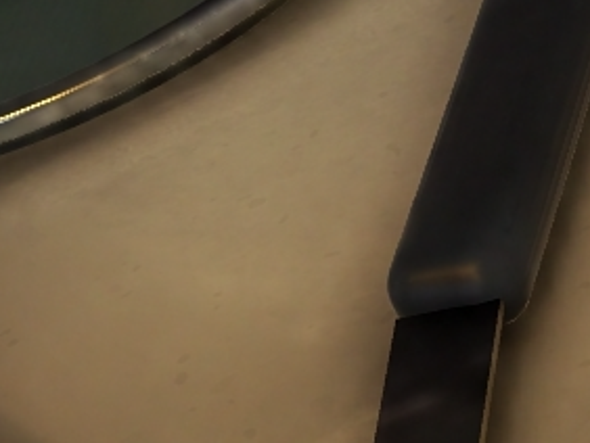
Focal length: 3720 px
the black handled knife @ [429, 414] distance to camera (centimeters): 51.3
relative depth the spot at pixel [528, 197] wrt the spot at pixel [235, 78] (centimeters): -8.1
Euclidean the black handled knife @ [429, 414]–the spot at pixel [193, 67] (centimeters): 12.9
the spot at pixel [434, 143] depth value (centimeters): 55.6
